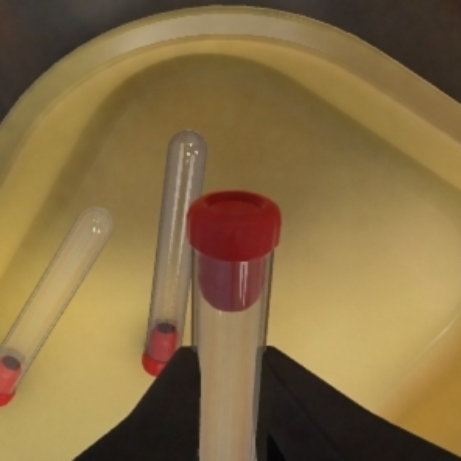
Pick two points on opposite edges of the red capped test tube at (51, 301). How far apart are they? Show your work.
True span ≈ 1.1 cm
Edges: (33, 291), (64, 309)
Span in the image = √((64 - 33)² + (309 - 291)²) = 36 px
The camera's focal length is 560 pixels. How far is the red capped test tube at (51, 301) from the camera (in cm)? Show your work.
Distance = focal length · true span / span in the image = 560 · 1.1 / 36 = 17.1 cm
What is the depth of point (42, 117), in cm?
10.1
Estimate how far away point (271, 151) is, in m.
0.17
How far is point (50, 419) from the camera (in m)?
0.21
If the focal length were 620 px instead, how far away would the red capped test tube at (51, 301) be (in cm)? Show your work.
Distance = focal length · true span / span in the image = 620 · 1.1 / 36 = 18.9 cm
